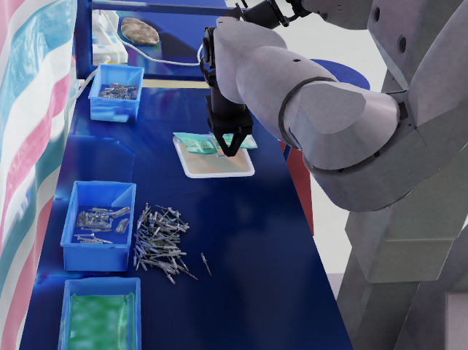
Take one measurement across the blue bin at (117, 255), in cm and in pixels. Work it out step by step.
Actual size ≈ 9.4 cm
Edge pixels: (65, 223), (131, 229)
Apparent size = sqrt((131 - 65)^2 + (229 - 223)^2) = 66 px
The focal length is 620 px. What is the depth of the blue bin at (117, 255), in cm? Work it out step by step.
Depth = focal length * actual size / apparent size = 620 * 9.4 / 66 = 88.3 cm
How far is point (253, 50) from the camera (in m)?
0.841
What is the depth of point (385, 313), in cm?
131.2
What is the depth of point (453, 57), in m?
0.598
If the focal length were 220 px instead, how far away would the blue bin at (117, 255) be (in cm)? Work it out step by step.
Depth = focal length * actual size / apparent size = 220 * 9.4 / 66 = 31.3 cm
